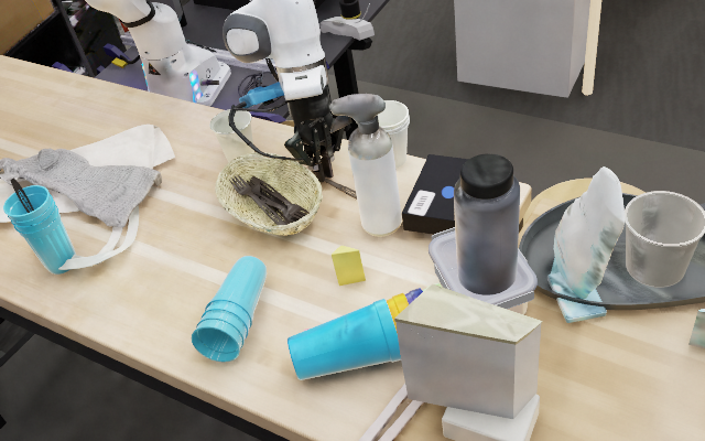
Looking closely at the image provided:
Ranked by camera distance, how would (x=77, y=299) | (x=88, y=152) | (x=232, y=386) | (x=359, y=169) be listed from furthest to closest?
(x=88, y=152) > (x=77, y=299) > (x=359, y=169) > (x=232, y=386)

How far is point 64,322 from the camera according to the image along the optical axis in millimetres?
1255

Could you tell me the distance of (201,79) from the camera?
1.838 meters

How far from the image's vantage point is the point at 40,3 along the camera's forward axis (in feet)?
8.692

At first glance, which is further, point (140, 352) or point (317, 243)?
point (317, 243)

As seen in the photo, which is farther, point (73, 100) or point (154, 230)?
point (73, 100)

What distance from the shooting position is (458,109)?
315.6 centimetres

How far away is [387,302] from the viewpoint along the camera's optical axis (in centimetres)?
108.7

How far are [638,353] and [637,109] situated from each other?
7.020 feet

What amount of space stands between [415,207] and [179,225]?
445 mm

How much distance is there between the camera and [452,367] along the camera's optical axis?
36.49 inches

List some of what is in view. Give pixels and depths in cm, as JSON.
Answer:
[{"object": "light gray cup", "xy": [666, 216], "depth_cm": 115.6}, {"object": "rectangular box", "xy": [443, 325], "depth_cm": 88.0}, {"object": "dark water bottle", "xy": [476, 236], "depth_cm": 100.9}, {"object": "blue cup", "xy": [361, 347], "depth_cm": 105.6}, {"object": "spray bottle", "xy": [372, 185], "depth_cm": 121.8}]

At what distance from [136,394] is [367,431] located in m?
1.505

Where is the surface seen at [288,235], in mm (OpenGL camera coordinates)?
(-113, -26, -1334)

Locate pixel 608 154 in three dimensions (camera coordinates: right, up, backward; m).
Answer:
(0.950, 0.243, -2.818)

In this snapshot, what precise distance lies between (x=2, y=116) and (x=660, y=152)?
2.194 m

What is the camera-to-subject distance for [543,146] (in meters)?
2.909

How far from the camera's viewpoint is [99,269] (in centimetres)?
133.5
